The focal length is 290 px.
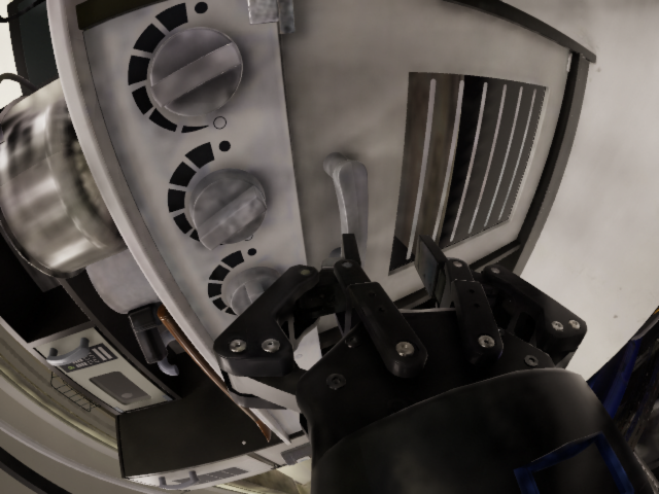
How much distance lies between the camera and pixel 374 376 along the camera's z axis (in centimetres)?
7.1

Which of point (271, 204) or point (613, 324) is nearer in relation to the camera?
point (271, 204)

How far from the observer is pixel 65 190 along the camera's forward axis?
8.3cm

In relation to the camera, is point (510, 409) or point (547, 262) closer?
point (510, 409)

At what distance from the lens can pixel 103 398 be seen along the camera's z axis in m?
0.399

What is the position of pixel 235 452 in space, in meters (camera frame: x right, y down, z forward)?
(-0.175, 0.381, 0.415)

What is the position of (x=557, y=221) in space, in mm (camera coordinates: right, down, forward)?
(378, -42, 368)

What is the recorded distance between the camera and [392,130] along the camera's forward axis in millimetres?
175

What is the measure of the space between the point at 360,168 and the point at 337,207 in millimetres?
46

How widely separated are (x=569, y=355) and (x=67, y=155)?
0.218m

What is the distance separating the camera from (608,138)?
23.8 cm

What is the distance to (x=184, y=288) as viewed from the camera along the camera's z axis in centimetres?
17.0

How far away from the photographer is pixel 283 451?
49.4 cm

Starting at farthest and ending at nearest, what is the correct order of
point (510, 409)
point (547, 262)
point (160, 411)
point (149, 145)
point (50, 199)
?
point (160, 411) > point (547, 262) > point (149, 145) > point (50, 199) > point (510, 409)

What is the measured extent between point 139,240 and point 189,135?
0.057 metres

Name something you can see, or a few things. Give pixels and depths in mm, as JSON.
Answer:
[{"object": "hob knob", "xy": [209, 61], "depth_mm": 87}]

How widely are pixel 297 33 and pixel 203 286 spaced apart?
16.2 cm

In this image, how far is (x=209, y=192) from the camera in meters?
0.132
